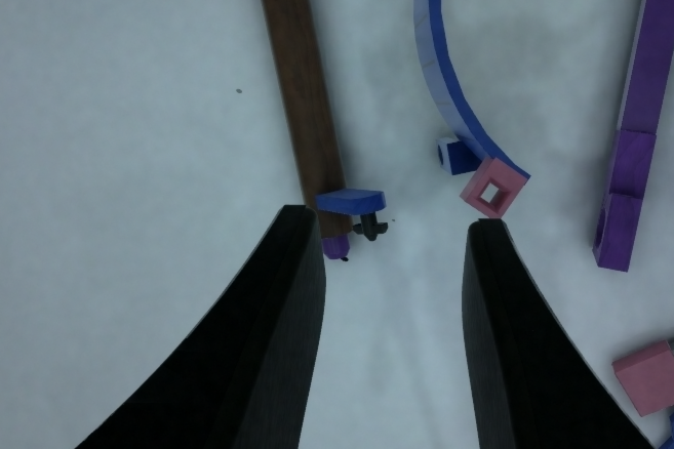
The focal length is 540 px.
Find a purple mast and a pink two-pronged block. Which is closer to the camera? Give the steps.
Purple mast: pixel (619, 177), depth ≈ 25.9 cm
Pink two-pronged block: pixel (658, 363), depth ≈ 28.7 cm
Compare the depths: 25.9 < 28.7
Closer to the camera: purple mast
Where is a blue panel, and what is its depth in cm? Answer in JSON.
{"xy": [482, 157], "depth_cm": 25.3}
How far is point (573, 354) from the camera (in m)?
0.071
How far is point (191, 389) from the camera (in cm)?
6.3
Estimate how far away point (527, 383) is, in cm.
6.7
